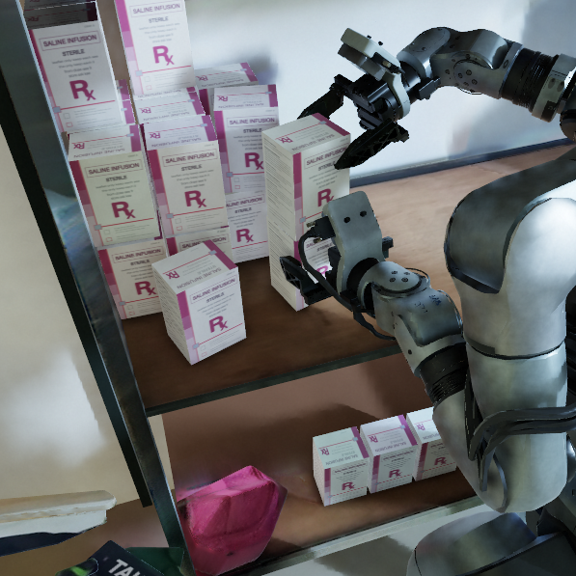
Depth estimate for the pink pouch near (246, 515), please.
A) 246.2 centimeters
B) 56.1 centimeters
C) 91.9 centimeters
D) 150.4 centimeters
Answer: C
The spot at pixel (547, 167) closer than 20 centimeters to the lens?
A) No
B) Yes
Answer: A
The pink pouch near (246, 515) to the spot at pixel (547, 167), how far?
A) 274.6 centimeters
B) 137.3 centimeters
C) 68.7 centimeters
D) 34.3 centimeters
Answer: C
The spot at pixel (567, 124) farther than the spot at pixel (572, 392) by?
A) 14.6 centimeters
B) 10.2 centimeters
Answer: A
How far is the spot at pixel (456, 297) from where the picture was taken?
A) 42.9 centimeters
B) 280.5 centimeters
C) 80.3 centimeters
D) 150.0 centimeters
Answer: C
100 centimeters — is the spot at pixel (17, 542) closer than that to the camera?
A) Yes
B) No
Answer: A
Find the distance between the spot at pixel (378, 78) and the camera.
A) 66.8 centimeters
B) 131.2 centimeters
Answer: A
